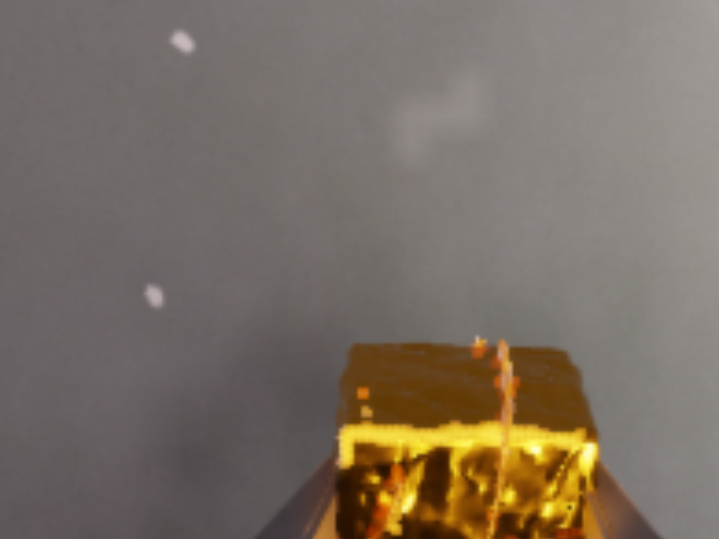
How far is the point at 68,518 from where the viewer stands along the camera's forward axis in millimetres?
251

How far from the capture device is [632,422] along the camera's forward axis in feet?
0.763

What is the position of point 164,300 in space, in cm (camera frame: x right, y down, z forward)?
(-3.6, 0.6, 23.9)

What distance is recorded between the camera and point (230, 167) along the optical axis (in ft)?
0.760

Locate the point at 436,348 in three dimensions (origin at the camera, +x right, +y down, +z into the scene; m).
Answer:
(0.011, 0.011, 0.177)

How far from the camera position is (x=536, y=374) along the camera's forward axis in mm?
167

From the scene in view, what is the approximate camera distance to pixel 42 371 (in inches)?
9.63

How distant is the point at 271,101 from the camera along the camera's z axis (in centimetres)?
22.8

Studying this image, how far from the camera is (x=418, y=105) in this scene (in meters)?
0.225

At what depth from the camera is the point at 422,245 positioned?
230 mm

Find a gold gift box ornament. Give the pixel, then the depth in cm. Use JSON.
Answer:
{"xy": [492, 507], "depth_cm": 15.0}
